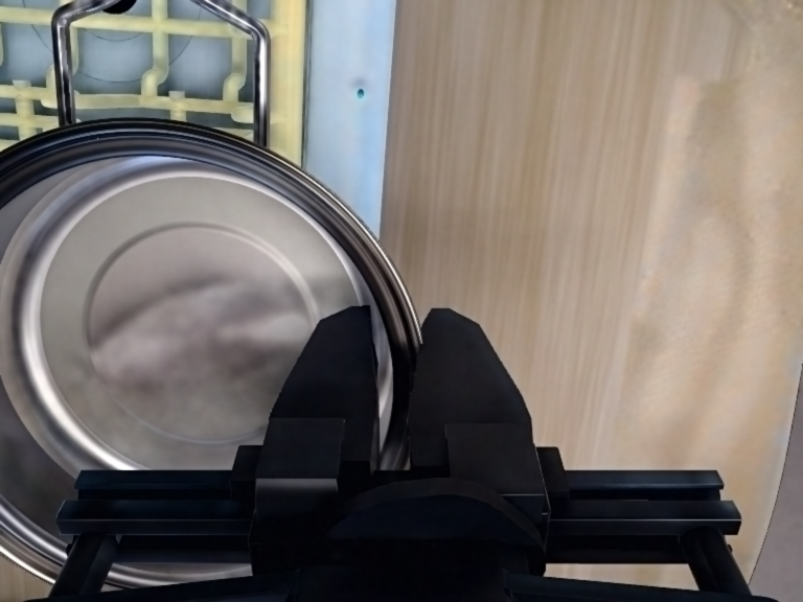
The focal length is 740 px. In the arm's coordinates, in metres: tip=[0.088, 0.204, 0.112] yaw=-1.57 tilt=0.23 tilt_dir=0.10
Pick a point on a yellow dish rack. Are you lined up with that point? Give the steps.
Yellow dish rack: pixel (177, 113)
Where the gripper would land: (409, 229)
Offset right in the image ~ -0.072 m
Offset up in the image ~ 0.046 m
Image right, in the arm's axes = (cos(yaw), sin(yaw)) = (cos(-1.57), sin(-1.57)) = (0.001, -1.000)
Image up, in the arm's axes = (-sin(yaw), cos(yaw)) = (1.000, 0.001)
Move = offset right * image right + offset up * image up = -0.072 * (0.001, -1.000) + 0.046 * (1.000, 0.001) = (0.046, 0.072) m
New position = tip + move = (0.088, 0.204) + (0.046, 0.072) = (0.134, 0.276) m
Distance to move = sqrt(0.046**2 + 0.072**2) = 0.085 m
Lined up (within 0.02 m)? 0.085 >= 0.02, so no
